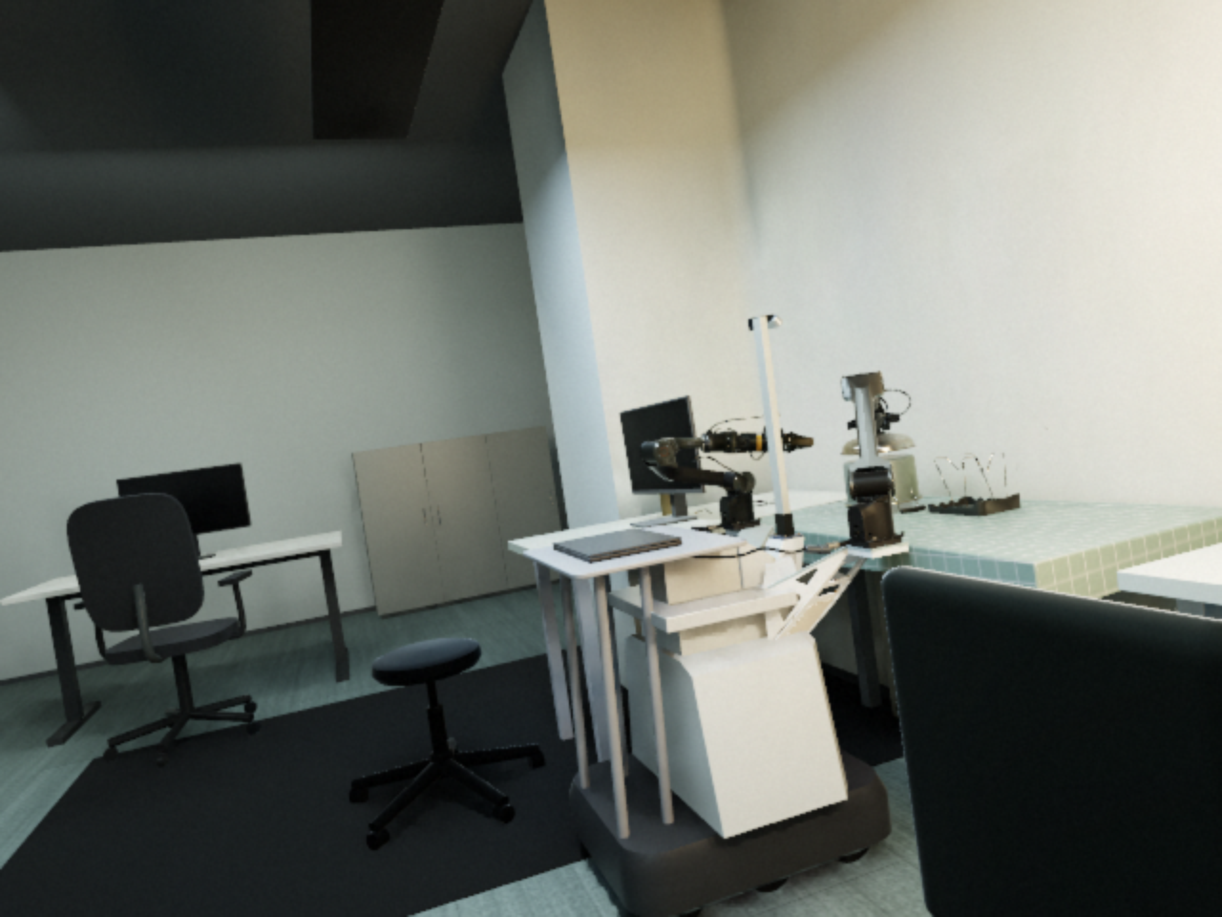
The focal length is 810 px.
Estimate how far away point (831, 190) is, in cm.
281.5
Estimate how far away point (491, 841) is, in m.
2.28
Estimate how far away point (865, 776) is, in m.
1.94
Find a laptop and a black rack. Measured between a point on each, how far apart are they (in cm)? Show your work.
Laptop: at (596, 553), depth ≈ 182.1 cm
Black rack: at (982, 509), depth ≈ 204.0 cm
Gap across the image ≈ 97.2 cm
Depth gap = 204.0 − 182.1 = 21.9 cm
Straight-line distance = √(gap across the image² + depth gap²) = √(97.2² + 21.9²) = 99.6 cm
